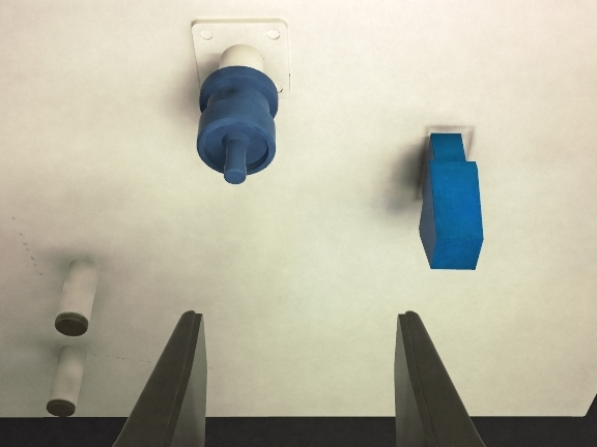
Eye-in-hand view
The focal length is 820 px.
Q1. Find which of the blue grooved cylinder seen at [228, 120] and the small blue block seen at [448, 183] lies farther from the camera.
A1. the small blue block

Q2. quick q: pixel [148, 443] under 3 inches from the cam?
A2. no

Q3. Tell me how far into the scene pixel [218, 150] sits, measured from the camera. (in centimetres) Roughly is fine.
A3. roughly 14 centimetres

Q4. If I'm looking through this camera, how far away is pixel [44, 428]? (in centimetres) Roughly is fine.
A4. roughly 28 centimetres

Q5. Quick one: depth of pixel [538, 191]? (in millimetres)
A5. roughly 182 millimetres

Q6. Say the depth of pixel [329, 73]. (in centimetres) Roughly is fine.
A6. roughly 16 centimetres

